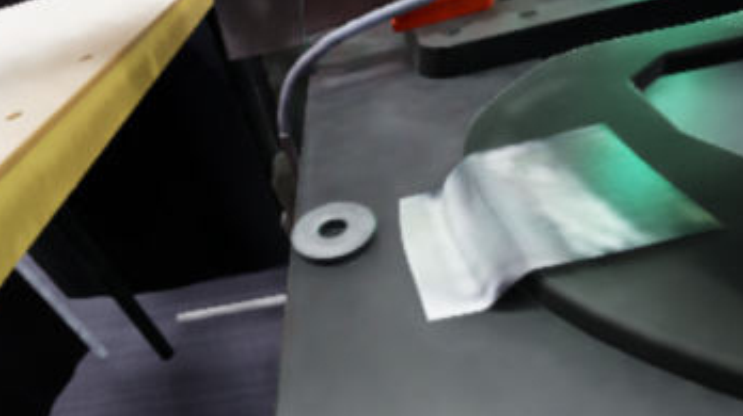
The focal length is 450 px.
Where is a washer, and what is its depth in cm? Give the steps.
Location: (351, 212)
Edges: (295, 247), (375, 220)
Apparent size = sqrt((375 - 295)^2 + (247 - 220)^2) = 84 px
Physical size ≈ 1.9 cm
Depth = focal length * physical size / apparent size = 450 * 1.9 / 84 = 10.2 cm
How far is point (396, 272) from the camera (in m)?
0.094
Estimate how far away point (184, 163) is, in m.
0.961
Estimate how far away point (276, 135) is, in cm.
102.2
